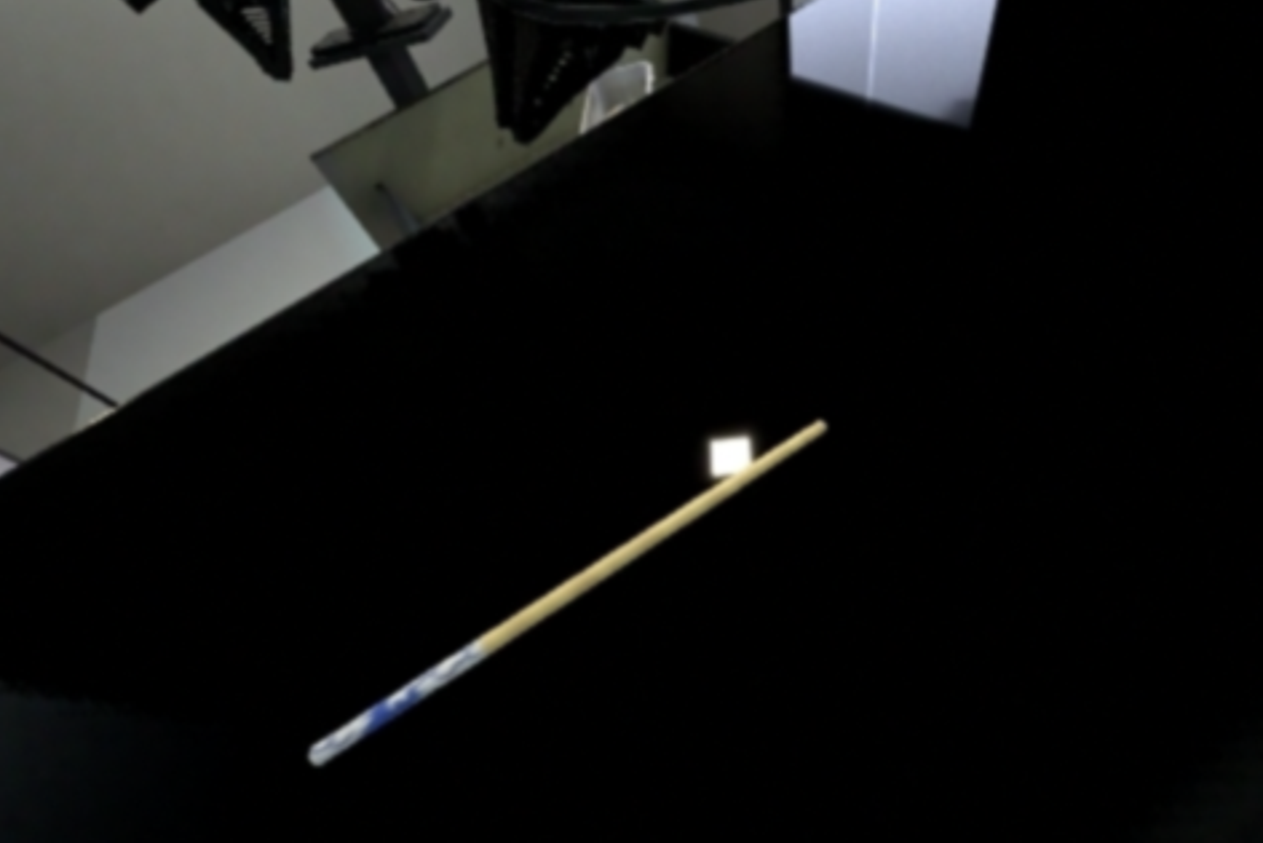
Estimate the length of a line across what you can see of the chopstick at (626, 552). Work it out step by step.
Real span: about 24.2 cm
Opposite edges: (310, 759), (823, 424)
Span in pixels = sqrt((823 - 310)^2 + (759 - 424)^2) = 613 px
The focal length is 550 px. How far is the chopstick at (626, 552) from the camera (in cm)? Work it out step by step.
Distance = focal length * real span / span in pixels = 550 * 24.2 / 613 = 21.7 cm
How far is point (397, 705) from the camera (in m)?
0.213
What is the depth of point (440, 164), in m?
0.821
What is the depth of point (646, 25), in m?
0.285
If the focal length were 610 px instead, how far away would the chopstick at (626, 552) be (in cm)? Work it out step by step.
Distance = focal length * real span / span in pixels = 610 * 24.2 / 613 = 24.1 cm
